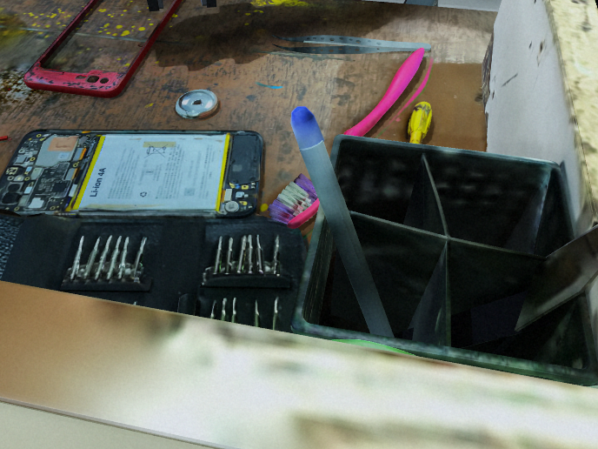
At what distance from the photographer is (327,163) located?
156mm

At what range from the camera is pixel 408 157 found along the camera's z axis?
19.1 centimetres

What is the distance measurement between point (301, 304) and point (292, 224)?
12.7cm

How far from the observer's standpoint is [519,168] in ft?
0.608

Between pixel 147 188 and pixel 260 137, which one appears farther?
pixel 260 137

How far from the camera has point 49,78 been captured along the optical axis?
0.356 m

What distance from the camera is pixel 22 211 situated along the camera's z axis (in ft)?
0.916

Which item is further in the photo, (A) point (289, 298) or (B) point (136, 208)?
(B) point (136, 208)

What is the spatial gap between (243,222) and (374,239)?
0.116 meters

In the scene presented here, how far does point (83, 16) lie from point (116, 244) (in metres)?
0.251

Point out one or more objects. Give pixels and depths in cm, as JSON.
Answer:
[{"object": "silver metal tweezers", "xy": [348, 41], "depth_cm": 37.5}, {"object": "blue capped marker", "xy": [372, 300], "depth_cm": 18.3}, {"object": "opened black phone", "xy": [80, 172], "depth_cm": 29.8}, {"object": "pink toothbrush", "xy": [289, 197], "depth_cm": 28.0}, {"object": "yellow screwdriver", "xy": [421, 115], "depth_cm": 31.5}, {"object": "silver cap", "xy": [193, 99], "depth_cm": 34.4}]

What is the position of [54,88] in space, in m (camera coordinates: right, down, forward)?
(-0.176, -0.098, 0.352)

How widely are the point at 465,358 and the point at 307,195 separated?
0.160m

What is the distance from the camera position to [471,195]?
0.203 metres

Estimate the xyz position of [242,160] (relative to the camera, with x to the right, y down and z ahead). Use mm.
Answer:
(-35, -40, 302)

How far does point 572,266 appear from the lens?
0.488 ft

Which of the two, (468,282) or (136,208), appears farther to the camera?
(136,208)

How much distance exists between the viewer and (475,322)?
0.182 meters
